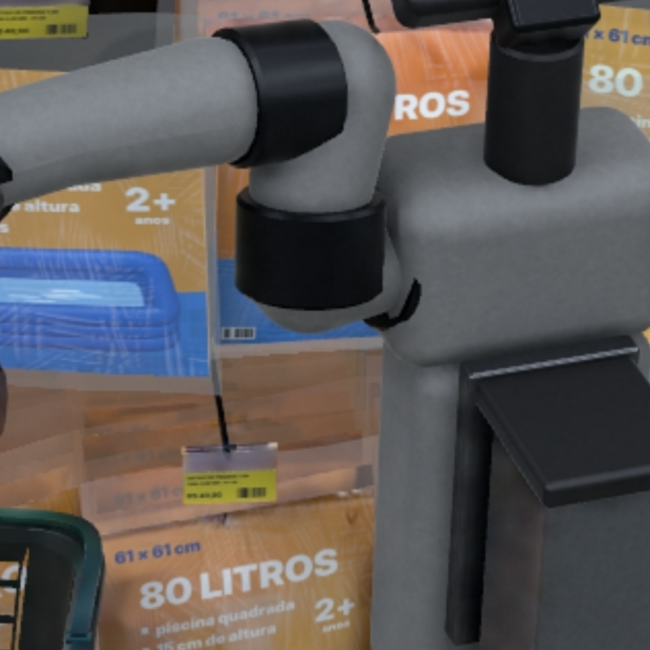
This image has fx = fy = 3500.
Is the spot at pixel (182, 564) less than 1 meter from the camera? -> no
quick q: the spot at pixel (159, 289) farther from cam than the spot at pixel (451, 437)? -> yes
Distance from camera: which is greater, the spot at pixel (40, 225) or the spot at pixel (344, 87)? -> The spot at pixel (40, 225) is further away.
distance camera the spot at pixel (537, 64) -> It's 2.18 meters away.
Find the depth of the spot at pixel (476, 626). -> Estimated at 2.36 meters.
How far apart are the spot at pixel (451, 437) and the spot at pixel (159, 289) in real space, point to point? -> Close to 0.60 meters.
